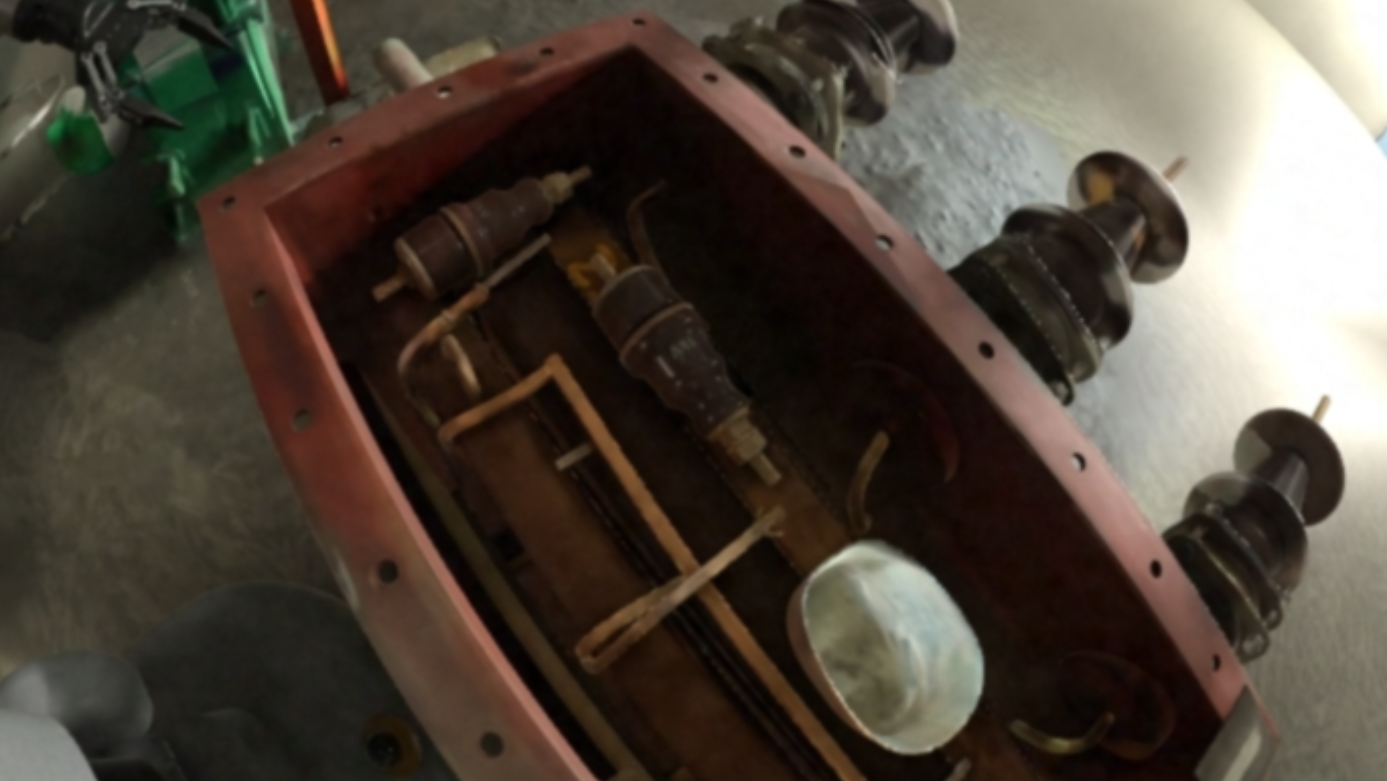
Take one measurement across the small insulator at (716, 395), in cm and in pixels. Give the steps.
Real span ≈ 9.5 cm
Opposite edges: (644, 323), (766, 444)
Span in pixels = √((766 - 644)² + (444 - 323)²) = 172 px
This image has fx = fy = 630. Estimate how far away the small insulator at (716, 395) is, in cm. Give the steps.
Distance = focal length × real span / span in pixels = 630 × 9.5 / 172 = 34.8 cm
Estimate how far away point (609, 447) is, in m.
0.338
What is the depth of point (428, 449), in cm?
68.2
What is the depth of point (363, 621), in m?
0.220
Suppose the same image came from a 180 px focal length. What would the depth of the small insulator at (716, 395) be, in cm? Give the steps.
Distance = focal length × real span / span in pixels = 180 × 9.5 / 172 = 9.9 cm
